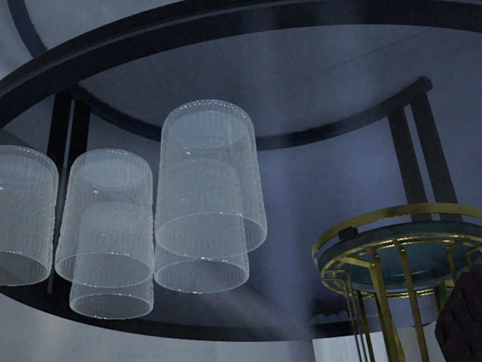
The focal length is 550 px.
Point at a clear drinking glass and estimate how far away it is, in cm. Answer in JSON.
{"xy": [201, 173], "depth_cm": 36.9}
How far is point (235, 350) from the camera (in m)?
1.779
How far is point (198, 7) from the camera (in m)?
0.343
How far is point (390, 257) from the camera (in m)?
0.637
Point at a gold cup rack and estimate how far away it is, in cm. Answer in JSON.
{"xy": [361, 267], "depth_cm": 66.4}
